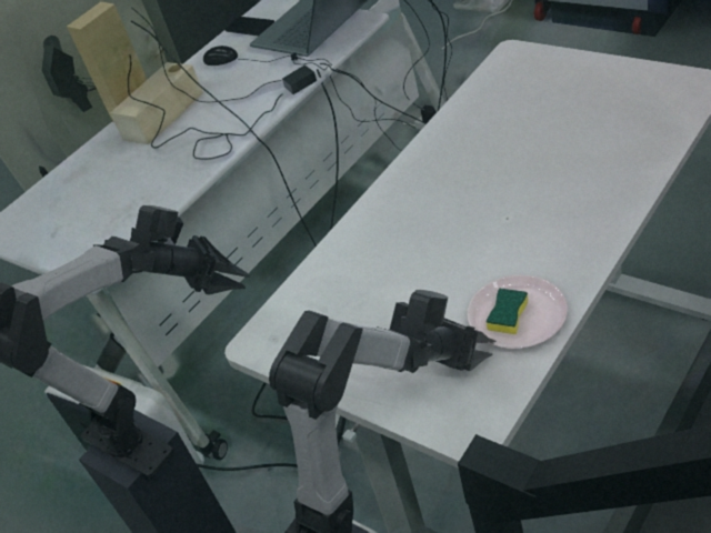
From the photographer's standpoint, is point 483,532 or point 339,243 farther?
point 339,243

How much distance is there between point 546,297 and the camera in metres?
1.747

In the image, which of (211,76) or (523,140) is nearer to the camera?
(523,140)

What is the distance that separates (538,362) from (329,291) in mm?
471

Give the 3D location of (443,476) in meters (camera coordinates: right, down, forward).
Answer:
(0.232, 0.552, 2.397)

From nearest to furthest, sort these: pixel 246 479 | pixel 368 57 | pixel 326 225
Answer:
pixel 246 479 → pixel 368 57 → pixel 326 225

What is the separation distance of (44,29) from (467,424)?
5.952 ft

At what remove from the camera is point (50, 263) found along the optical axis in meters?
2.123

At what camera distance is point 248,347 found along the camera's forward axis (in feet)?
5.988

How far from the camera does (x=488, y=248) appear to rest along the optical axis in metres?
1.882

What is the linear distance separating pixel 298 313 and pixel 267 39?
3.618 ft

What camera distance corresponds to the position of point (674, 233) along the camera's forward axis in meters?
2.846

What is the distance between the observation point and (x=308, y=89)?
2437 millimetres

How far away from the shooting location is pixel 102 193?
2.283 meters

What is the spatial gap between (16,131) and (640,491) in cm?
259.3

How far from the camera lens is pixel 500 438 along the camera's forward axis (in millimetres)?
1546

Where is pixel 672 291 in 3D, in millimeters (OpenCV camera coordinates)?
(914, 72, 2633)
